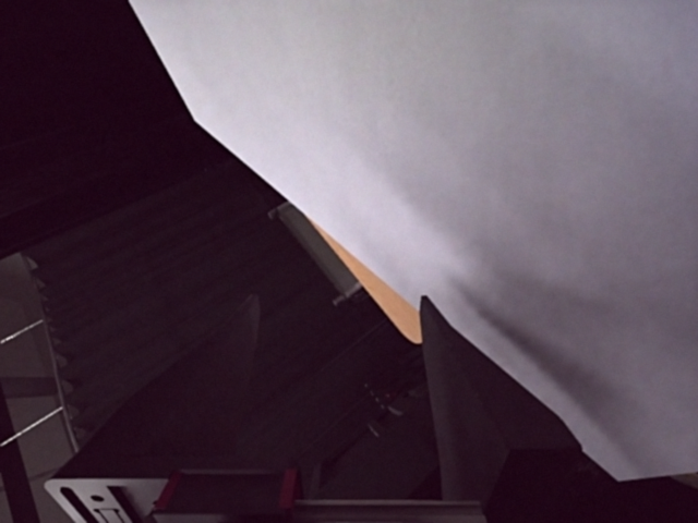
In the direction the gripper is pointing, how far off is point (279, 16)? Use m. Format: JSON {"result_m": 0.06}
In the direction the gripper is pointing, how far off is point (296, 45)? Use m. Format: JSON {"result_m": 0.06}
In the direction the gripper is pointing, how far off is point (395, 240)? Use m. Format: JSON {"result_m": 0.04}
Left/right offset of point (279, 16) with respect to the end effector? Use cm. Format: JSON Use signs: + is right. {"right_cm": -3}
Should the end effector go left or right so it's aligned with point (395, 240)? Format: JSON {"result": "right"}
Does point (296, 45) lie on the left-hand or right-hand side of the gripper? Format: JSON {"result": "left"}
